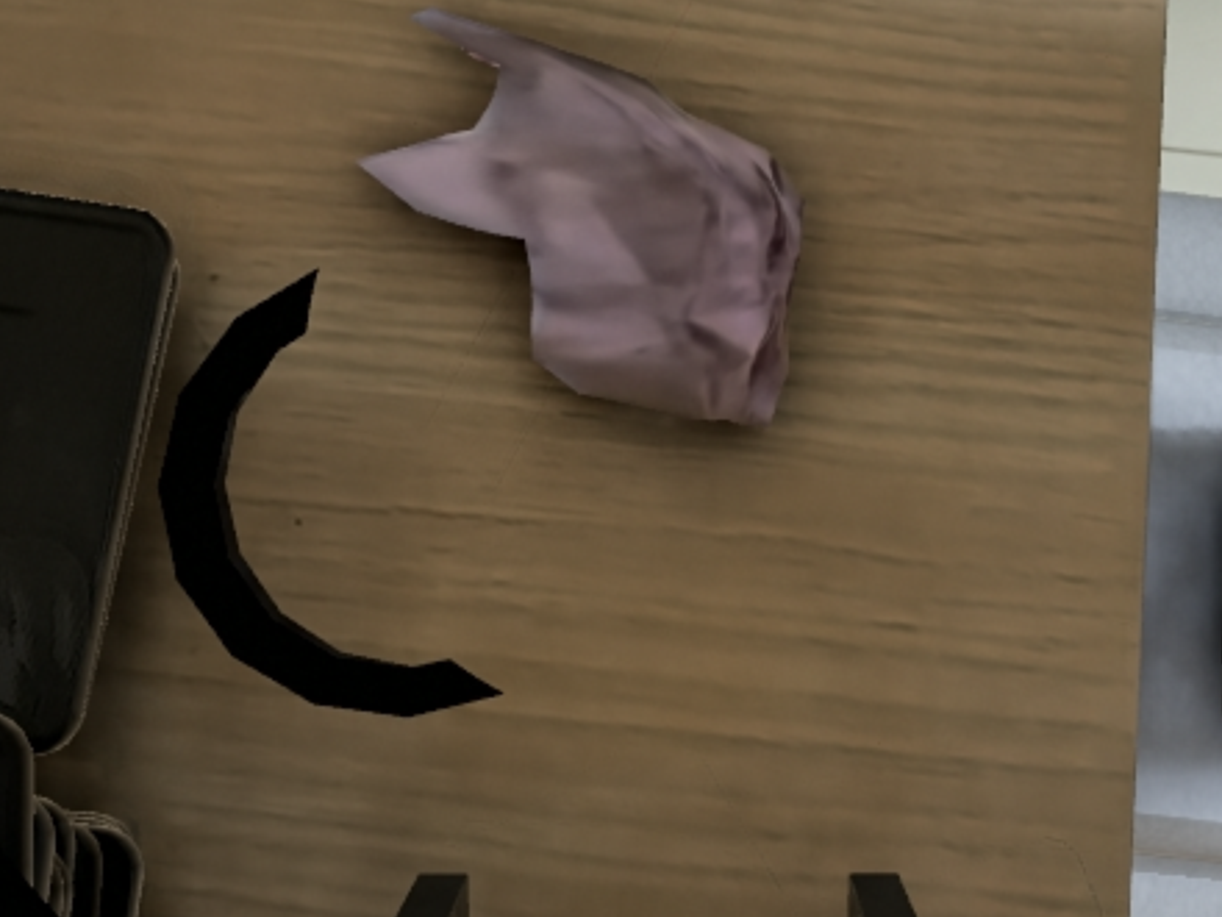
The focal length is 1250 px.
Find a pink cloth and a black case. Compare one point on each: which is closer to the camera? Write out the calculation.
Pink cloth: pixel (620, 209), depth ≈ 24.8 cm
Black case: pixel (115, 904), depth ≈ 20.4 cm
Comparison: 20.4 < 24.8
Closer to the camera: black case
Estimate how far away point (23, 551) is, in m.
0.231
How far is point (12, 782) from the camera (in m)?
0.167
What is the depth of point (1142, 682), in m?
0.674
